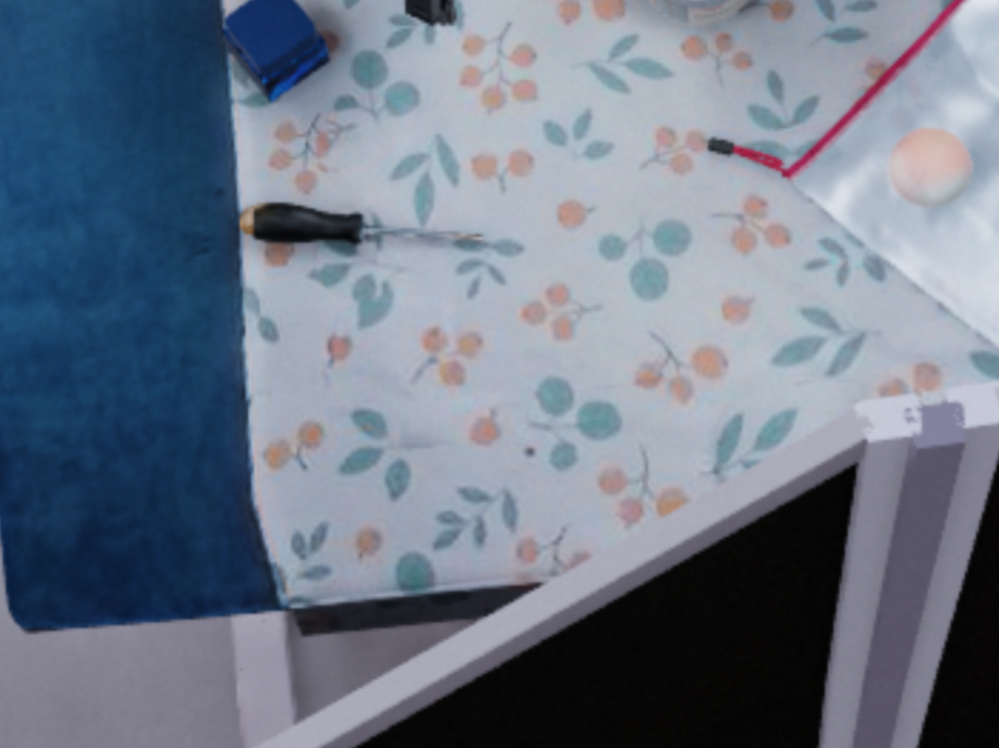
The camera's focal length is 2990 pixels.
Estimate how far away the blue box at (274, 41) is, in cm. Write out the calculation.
Actual span ≈ 8.1 cm
Edge pixels: (247, 3), (302, 80)
Span in the image = √((302 - 247)² + (80 - 3)²) = 95 px
Distance from the camera = focal length · actual span / span in the image = 2990 · 8.1 / 95 = 254.9 cm
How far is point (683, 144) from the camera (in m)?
2.406
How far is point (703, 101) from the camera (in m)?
2.418
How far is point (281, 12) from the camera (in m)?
2.456
